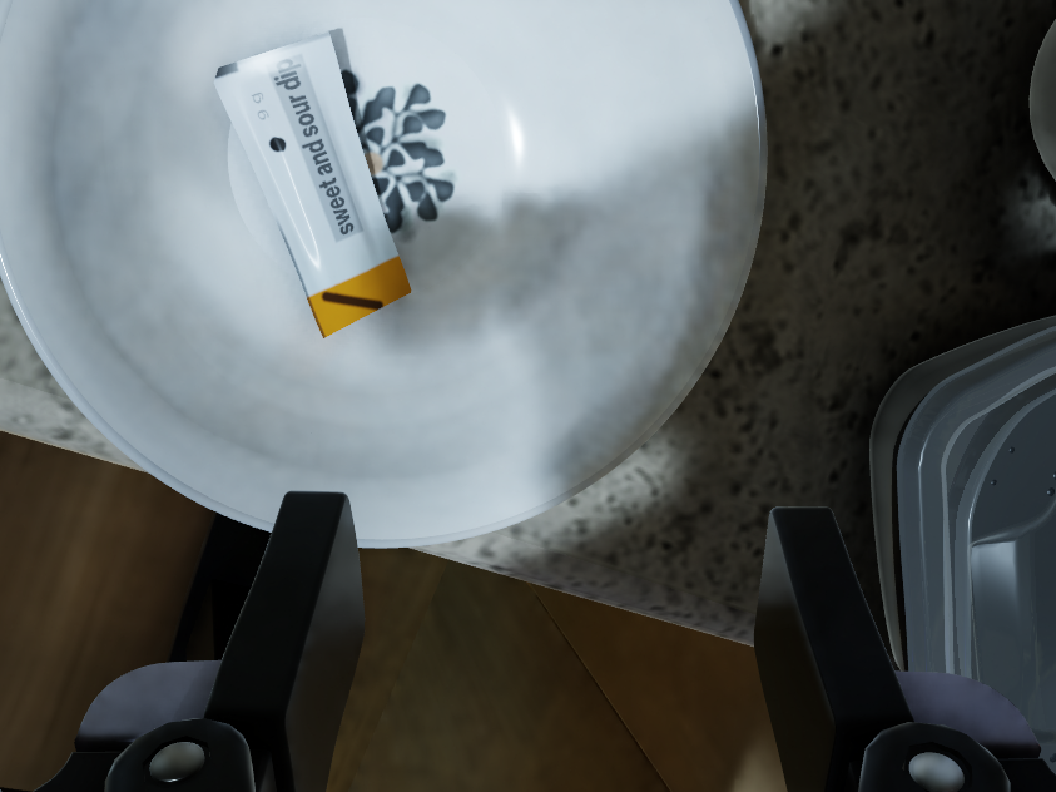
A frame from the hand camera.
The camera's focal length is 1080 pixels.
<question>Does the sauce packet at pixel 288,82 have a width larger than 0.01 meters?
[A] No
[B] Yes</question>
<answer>[B] Yes</answer>
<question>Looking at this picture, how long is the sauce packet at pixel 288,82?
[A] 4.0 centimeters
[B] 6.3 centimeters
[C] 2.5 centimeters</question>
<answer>[B] 6.3 centimeters</answer>
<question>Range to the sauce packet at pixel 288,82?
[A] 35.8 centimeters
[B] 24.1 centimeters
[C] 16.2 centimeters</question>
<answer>[B] 24.1 centimeters</answer>
